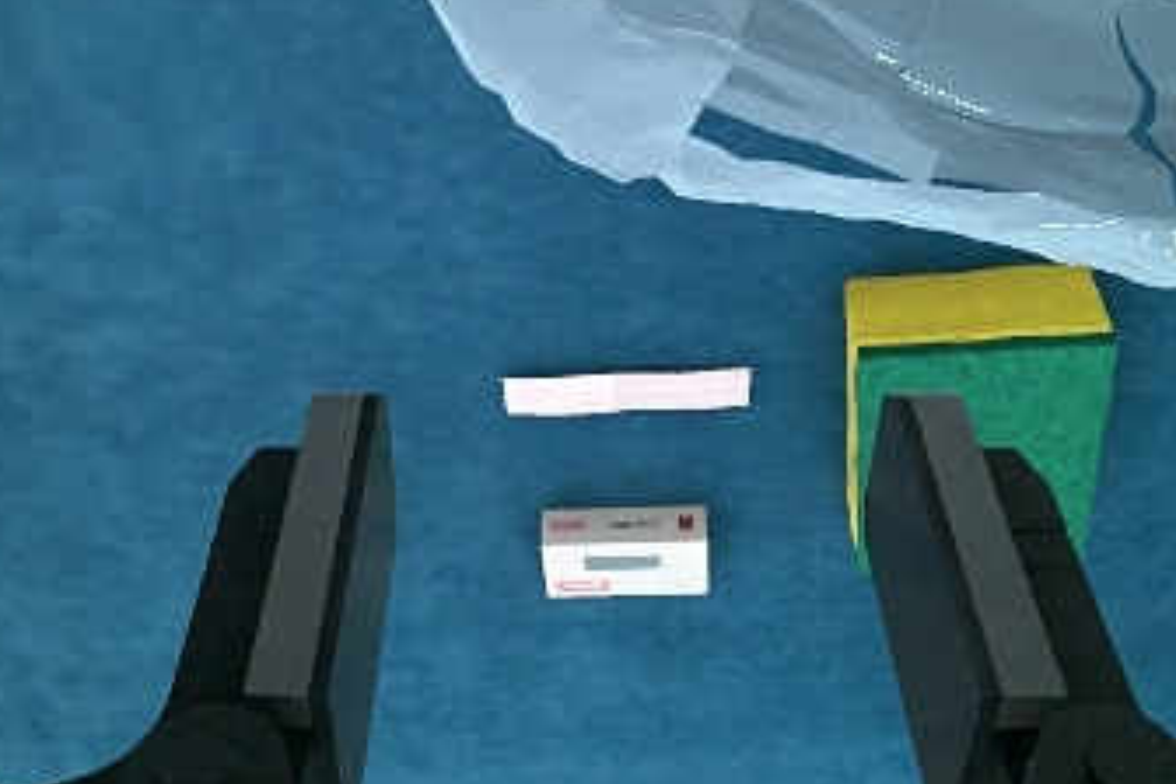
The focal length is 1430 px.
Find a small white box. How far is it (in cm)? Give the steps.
Pixel: (652, 554)
Endpoints: (543, 553), (706, 549)
Size in pixels = √((706 - 543)² + (553 - 549)²) = 163 px
Actual size ≈ 5.5 cm
Distance from the camera = focal length · actual size / size in pixels = 1430 · 5.5 / 163 = 48.3 cm
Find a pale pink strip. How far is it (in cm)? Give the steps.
Pixel: (694, 397)
Endpoints: (504, 395), (748, 387)
Size in pixels = √((748 - 504)² + (395 - 387)²) = 244 px
Actual size ≈ 7.6 cm
Distance from the camera = focal length · actual size / size in pixels = 1430 · 7.6 / 244 = 44.5 cm
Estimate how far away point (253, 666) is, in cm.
11.3
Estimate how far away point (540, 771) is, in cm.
60.6
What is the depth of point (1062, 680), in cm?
11.2
